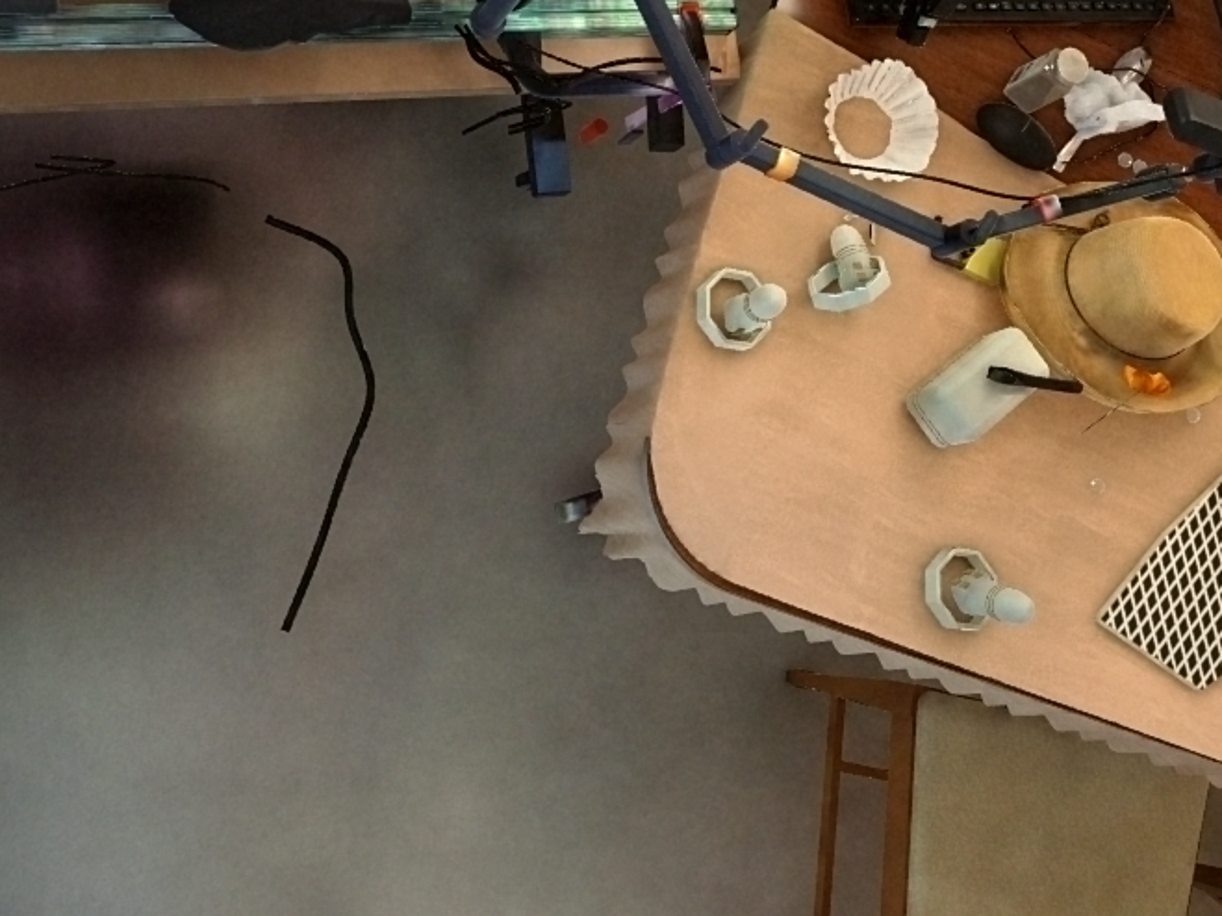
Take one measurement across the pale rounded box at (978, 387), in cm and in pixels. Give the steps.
Actual size ≈ 15.5 cm
Opposite edges: (914, 417), (1041, 359)
Size in pixels = √((1041 − 914)² + (417 − 359)²) = 140 px
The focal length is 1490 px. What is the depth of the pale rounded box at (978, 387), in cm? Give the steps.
Distance from the camera = focal length × actual size ÷ size in pixels = 1490 × 15.5 ÷ 140 = 165.0 cm
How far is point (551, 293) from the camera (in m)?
2.45
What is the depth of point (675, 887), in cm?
231.5
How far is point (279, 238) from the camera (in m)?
2.35
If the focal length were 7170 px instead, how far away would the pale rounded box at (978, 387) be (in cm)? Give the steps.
Distance from the camera = focal length × actual size ÷ size in pixels = 7170 × 15.5 ÷ 140 = 793.8 cm
